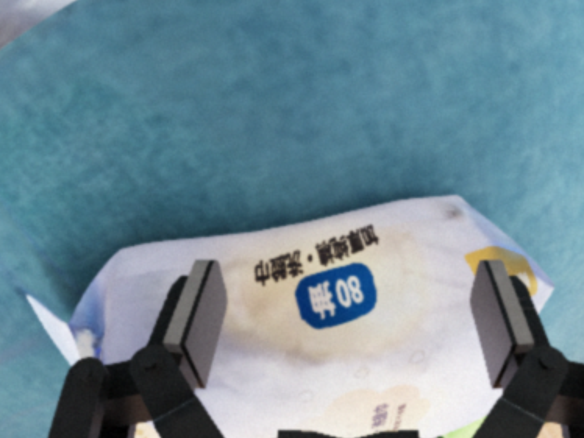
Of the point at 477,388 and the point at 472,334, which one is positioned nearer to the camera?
the point at 472,334

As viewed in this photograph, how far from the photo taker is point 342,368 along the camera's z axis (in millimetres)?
147

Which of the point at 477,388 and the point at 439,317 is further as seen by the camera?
the point at 477,388

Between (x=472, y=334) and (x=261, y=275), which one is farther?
(x=261, y=275)

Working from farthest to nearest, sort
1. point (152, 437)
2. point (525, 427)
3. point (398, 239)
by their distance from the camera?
point (398, 239) > point (152, 437) > point (525, 427)

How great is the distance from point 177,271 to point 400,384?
0.108 meters

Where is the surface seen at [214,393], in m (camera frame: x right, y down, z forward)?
(-0.029, 0.062, 0.140)

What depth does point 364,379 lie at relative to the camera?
14.7 centimetres

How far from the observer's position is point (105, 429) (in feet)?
0.340

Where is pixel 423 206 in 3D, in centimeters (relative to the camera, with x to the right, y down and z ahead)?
(7.2, -0.7, 22.2)

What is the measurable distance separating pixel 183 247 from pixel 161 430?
5.13 inches

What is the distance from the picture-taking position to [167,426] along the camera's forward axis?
0.261 ft

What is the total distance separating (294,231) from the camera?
21.3 cm

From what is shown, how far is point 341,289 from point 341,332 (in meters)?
0.024

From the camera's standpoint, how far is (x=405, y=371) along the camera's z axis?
0.149 metres

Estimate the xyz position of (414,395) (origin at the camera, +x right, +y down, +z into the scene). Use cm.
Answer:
(4.8, 7.2, 15.5)

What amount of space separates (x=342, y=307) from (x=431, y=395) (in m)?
0.055

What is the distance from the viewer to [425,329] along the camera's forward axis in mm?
153

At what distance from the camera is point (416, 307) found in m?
0.159

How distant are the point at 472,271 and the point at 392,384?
0.207 ft

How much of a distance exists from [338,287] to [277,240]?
0.045m

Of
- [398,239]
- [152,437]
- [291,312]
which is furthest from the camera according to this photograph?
[398,239]

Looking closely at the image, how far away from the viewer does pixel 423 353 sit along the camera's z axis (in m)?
0.150
